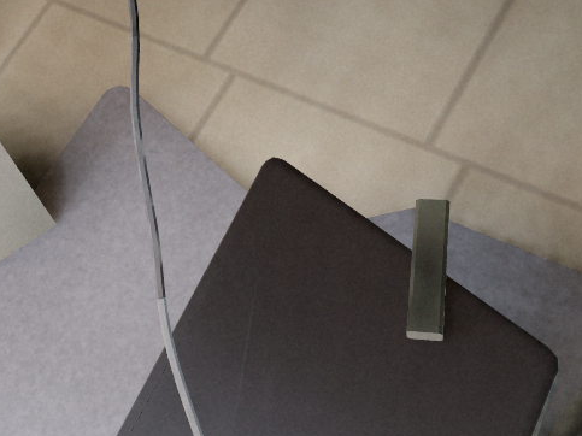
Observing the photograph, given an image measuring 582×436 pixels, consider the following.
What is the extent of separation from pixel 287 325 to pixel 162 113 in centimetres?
73.6

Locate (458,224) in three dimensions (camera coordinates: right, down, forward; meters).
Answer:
(0.199, 0.008, 0.987)

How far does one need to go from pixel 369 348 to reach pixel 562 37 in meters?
0.77

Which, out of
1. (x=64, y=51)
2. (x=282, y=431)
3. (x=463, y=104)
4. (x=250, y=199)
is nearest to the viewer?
(x=282, y=431)

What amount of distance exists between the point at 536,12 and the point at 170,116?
508 mm

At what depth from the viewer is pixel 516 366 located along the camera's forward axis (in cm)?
41.3

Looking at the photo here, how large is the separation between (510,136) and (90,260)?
0.56 metres

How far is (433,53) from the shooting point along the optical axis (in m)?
1.09

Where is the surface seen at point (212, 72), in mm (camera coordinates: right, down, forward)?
(-111, -205, 1145)

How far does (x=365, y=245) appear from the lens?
0.46 m

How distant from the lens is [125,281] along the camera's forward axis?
1023 mm

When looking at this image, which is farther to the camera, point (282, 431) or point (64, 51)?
point (64, 51)

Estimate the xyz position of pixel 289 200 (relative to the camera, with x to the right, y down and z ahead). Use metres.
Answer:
(-0.001, -0.010, 0.480)

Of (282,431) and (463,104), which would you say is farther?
(463,104)

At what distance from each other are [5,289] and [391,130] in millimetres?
548

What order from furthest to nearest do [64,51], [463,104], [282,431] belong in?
[64,51], [463,104], [282,431]

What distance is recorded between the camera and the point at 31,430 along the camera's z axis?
0.96m

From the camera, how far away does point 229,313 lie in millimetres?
458

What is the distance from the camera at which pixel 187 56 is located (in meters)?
1.16

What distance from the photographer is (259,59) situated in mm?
1140

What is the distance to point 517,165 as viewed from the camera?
1010mm

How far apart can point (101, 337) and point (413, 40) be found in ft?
1.86
